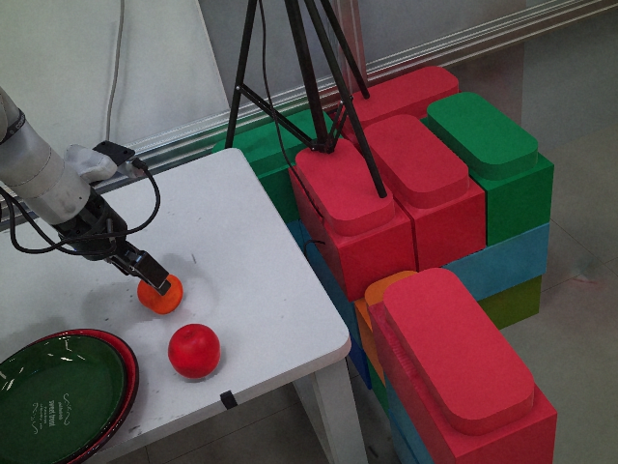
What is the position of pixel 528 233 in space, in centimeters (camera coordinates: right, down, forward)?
(46.0, 0.3, 136.7)

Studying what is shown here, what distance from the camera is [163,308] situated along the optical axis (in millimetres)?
1013

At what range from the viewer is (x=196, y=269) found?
1.098 metres

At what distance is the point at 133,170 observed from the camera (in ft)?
2.854

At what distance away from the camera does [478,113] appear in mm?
1384

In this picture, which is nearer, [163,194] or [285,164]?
[163,194]

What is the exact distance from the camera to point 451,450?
873 mm

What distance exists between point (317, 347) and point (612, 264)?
1048 millimetres

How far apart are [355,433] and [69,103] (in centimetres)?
90.2

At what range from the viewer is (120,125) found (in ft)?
4.798

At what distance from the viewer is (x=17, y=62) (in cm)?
130.9

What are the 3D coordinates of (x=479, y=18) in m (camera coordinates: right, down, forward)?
(0.435, -0.543, 1.665)

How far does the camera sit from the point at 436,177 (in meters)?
1.241

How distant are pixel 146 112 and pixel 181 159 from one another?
0.419ft

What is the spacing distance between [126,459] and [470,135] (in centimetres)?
103.7

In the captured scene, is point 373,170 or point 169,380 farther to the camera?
point 373,170

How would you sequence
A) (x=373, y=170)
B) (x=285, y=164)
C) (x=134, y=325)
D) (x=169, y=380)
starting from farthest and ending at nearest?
1. (x=285, y=164)
2. (x=373, y=170)
3. (x=134, y=325)
4. (x=169, y=380)
